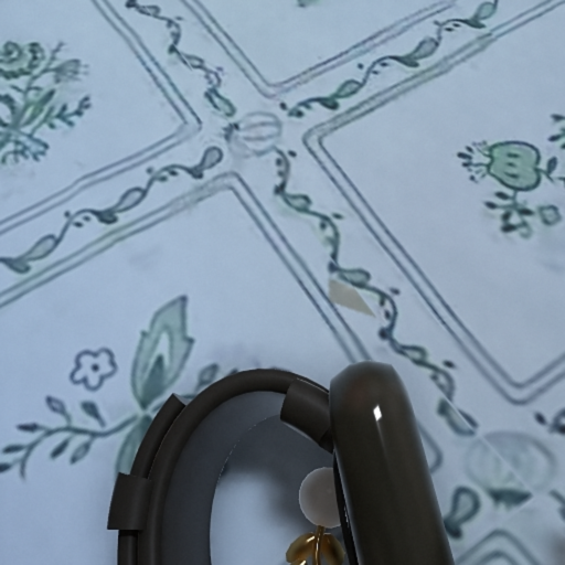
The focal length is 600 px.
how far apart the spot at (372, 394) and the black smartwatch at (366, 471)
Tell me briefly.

~0.9 cm

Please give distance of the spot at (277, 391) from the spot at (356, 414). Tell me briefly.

Close to 1.5 cm.

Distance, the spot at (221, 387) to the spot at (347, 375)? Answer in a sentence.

The distance is about 1.9 cm.

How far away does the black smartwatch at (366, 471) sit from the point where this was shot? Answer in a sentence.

I'd say 7.2 cm.

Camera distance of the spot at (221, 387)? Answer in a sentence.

I'd estimate 8.7 cm.

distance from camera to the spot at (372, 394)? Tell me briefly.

About 7.5 cm from the camera.

